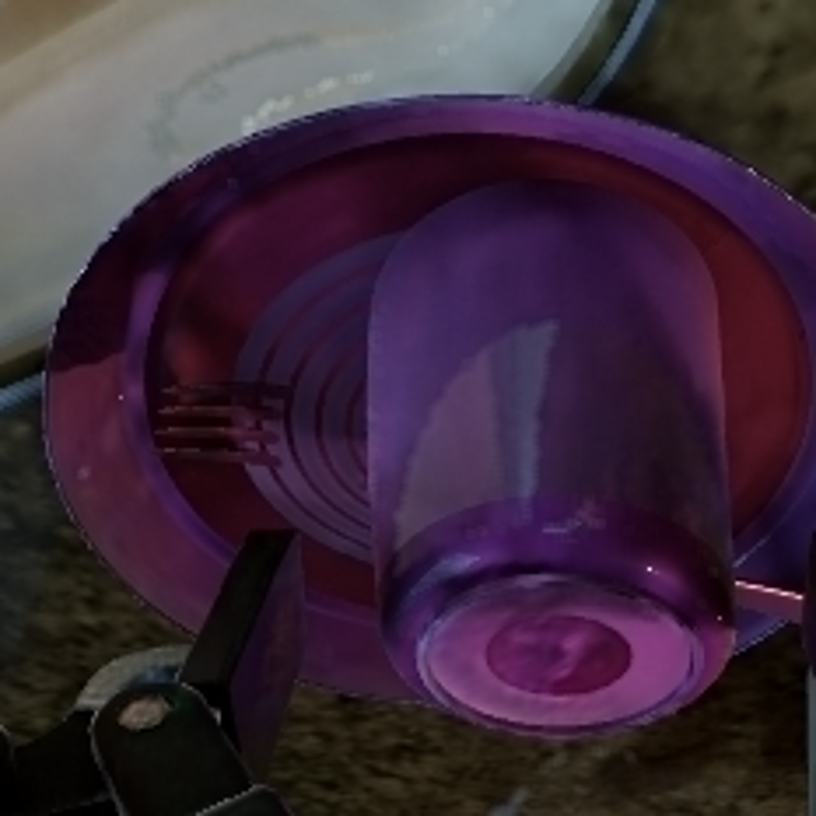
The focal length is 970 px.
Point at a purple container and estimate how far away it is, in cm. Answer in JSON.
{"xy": [607, 611], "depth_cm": 14.3}
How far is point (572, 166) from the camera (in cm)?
18.5
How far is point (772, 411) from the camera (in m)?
0.227
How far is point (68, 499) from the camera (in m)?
0.218
